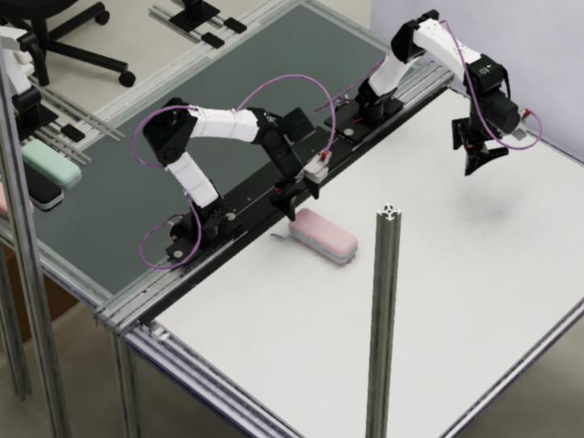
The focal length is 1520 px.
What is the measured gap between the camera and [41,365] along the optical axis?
389.2 cm

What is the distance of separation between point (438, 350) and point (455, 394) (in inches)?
5.12

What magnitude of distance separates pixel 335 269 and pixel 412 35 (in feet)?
1.931

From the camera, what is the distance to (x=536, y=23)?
383.3 cm

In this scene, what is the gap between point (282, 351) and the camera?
136.81 inches

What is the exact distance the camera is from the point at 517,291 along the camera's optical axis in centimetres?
360.0

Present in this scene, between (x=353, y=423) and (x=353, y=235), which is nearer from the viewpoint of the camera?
(x=353, y=423)

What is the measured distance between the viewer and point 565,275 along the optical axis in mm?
3637

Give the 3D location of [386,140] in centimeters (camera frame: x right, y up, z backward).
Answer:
(24.7, 20.5, -396.9)

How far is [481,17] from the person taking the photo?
3.967 meters

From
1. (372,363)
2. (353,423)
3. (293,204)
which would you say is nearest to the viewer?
(372,363)

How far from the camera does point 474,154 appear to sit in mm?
3584

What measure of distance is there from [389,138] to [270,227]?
43.9 centimetres

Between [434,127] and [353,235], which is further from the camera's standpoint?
[434,127]

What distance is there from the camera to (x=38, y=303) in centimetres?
370.3

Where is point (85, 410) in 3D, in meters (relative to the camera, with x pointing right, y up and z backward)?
(-0.586, -0.543, -4.304)

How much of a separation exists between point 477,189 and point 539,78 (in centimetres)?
34.8
